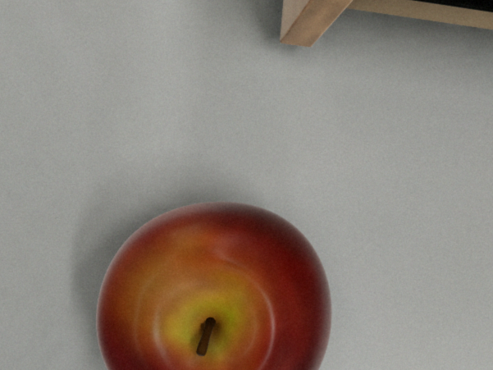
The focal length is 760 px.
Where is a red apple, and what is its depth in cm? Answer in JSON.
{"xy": [203, 337], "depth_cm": 24.0}
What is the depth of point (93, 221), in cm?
31.1
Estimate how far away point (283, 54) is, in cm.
33.7
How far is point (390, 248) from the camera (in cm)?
32.8
